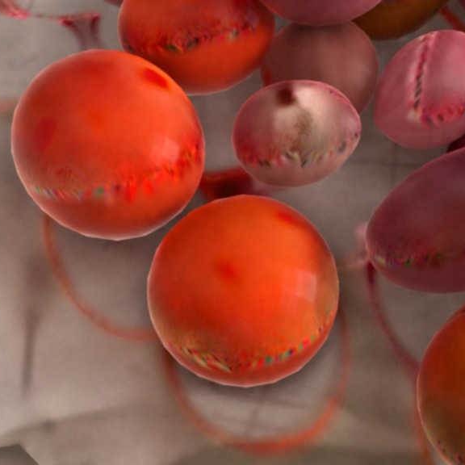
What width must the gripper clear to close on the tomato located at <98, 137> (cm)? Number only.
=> 4.6
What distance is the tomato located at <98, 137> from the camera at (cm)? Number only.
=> 10.5
